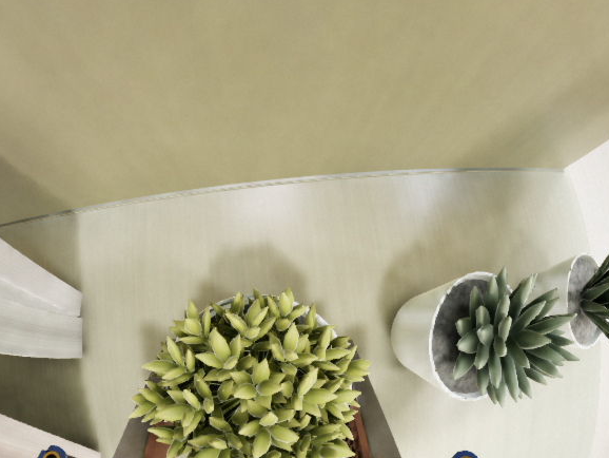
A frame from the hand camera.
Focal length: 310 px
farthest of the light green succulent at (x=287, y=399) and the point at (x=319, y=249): the point at (x=319, y=249)
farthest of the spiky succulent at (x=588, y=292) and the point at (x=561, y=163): the point at (x=561, y=163)
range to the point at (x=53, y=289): 11.9 cm
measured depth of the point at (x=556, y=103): 12.1 cm
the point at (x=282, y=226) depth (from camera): 17.5 cm
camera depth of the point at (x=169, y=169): 14.5 cm
